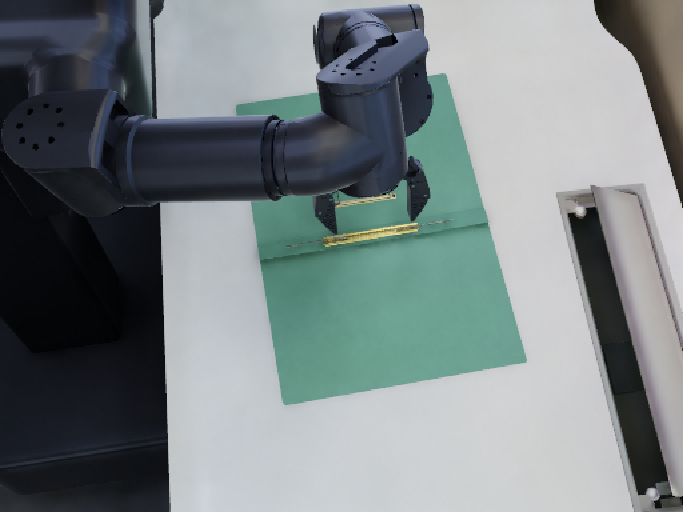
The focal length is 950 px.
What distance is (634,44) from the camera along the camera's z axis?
1686mm

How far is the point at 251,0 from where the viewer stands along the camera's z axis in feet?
5.41

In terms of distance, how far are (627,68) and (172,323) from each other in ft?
2.79

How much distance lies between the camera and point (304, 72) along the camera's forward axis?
1579mm

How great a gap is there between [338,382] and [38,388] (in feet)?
2.41

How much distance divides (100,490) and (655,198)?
1292 mm

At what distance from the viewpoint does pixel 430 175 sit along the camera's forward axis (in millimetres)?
1485

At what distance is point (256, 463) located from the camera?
1.29 metres

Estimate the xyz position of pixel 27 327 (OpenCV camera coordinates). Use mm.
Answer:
(-570, 129, 1717)

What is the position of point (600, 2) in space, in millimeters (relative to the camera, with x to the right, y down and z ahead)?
(505, -495, 1844)

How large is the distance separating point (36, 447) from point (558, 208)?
103.4 centimetres

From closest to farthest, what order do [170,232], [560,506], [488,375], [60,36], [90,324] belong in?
[60,36], [560,506], [488,375], [170,232], [90,324]

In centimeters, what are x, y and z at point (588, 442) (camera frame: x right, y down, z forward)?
(33.9, 25.5, 129.8)

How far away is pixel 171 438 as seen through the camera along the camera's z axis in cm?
131.0

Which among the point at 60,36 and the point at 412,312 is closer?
the point at 60,36

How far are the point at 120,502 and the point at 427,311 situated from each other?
38.37 inches

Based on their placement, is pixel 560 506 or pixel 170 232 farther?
pixel 170 232

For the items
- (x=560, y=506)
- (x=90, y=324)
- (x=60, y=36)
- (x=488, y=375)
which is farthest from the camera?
(x=90, y=324)

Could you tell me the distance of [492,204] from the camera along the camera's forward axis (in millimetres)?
1463

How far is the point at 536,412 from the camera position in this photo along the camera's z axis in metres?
1.32

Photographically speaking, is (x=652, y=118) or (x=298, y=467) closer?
(x=298, y=467)

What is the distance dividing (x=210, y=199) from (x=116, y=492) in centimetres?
127.4

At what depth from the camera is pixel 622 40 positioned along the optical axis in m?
1.74
